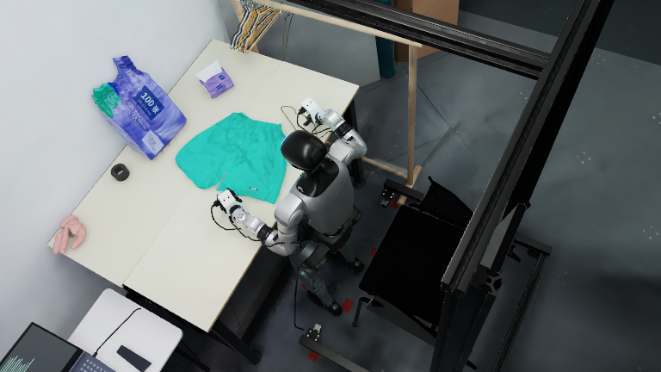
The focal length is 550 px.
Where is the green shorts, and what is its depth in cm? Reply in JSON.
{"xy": [245, 163], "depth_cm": 223.9}
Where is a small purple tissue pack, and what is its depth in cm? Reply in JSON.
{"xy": [211, 79], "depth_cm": 241.0}
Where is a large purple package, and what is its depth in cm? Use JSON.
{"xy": [140, 108], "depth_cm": 220.0}
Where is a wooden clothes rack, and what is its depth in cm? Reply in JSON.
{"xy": [415, 173], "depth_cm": 298.4}
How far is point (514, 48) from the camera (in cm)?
104.9
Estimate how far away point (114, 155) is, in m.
2.338
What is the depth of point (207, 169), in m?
2.256
